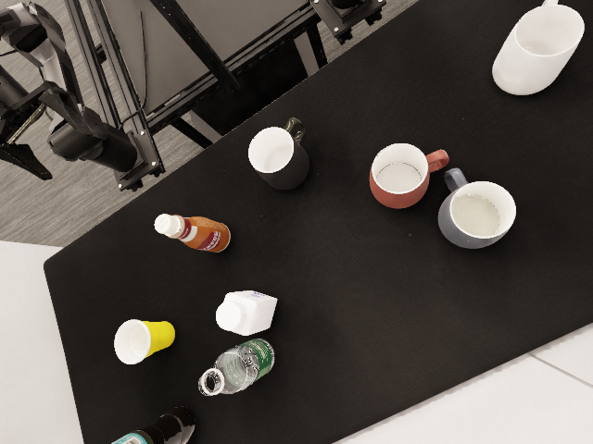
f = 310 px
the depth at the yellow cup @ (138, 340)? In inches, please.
~23.2 inches

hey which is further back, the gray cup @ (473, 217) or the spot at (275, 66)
the spot at (275, 66)

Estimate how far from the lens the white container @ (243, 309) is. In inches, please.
~18.2 inches

